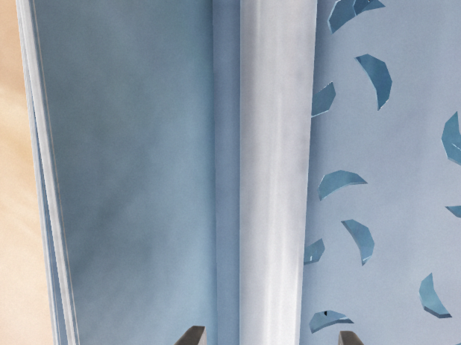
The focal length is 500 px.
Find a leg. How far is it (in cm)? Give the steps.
Pixel: (266, 328)
Edges: (240, 178), (308, 178)
Apparent size = 308 − 240 = 68 px
Real size ≈ 1.6 cm
Depth = focal length × real size ÷ apparent size = 500 × 1.6 ÷ 68 = 11.8 cm
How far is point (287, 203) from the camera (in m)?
0.113
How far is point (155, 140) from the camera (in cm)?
10.3
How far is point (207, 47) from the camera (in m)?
0.118
